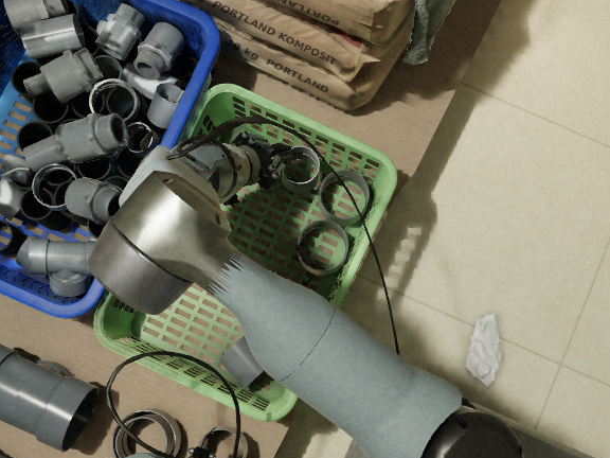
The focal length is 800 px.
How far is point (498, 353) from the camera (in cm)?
149.7
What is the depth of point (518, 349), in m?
1.52
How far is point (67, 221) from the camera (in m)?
1.35
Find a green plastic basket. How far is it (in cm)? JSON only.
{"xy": [113, 329], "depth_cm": 125.5}
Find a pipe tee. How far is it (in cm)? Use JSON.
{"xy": [34, 391], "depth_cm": 120.7}
